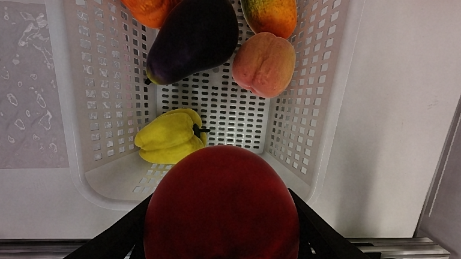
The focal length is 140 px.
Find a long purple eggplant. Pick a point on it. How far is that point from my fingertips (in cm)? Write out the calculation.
Where the fingertips would meet: pixel (224, 196), depth ≈ 9.4 cm
Long purple eggplant: pixel (204, 30), depth ≈ 14.2 cm
Ahead = object depth - fingertip depth = 14.2 - 9.4 = 4.8 cm
Right of the fingertips ≈ -2.3 cm
Down from the fingertips ≈ -14.5 cm
Straight-line distance = √(ahead² + right² + down²) = √(4.8² + (-2.3)² + (-14.5)²) = 15.4 cm
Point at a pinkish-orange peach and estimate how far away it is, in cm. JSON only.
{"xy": [274, 57], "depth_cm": 14.6}
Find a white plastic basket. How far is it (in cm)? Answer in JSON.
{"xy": [118, 188], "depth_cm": 16.3}
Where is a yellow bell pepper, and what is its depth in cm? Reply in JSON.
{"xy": [174, 129], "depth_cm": 16.4}
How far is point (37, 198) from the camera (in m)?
0.260
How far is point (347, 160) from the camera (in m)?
0.263
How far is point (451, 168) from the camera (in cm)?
28.7
